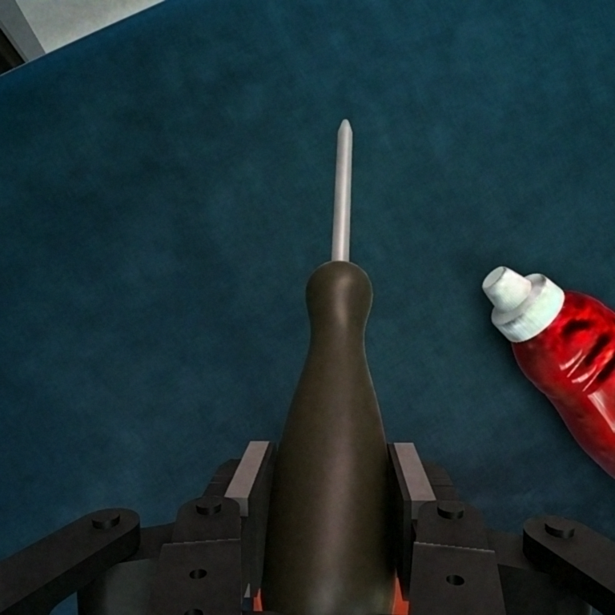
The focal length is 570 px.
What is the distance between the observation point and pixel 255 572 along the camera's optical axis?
0.391 feet

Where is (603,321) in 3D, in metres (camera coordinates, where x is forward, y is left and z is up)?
(0.315, -0.164, -0.008)

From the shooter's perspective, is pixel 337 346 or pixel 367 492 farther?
pixel 337 346

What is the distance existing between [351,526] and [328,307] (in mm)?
64

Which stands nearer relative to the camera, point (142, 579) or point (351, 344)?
point (142, 579)

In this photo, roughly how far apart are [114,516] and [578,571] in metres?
0.080

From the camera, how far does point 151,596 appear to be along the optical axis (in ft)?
0.246

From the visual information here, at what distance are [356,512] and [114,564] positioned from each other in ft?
0.172

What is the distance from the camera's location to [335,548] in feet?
0.397

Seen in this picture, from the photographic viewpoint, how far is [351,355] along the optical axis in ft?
0.515

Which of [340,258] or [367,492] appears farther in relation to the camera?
[340,258]

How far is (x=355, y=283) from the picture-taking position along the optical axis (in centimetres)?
17.0

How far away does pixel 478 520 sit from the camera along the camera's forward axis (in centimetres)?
10.5

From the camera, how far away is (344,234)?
0.191 m

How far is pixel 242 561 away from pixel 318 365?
0.188ft

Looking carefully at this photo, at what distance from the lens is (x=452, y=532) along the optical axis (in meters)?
0.101

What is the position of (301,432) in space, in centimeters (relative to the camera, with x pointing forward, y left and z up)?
(14.0, 0.1, -3.1)

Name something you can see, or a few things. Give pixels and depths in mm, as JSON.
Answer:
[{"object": "dark brown screwdriver", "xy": [332, 485], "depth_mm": 129}]
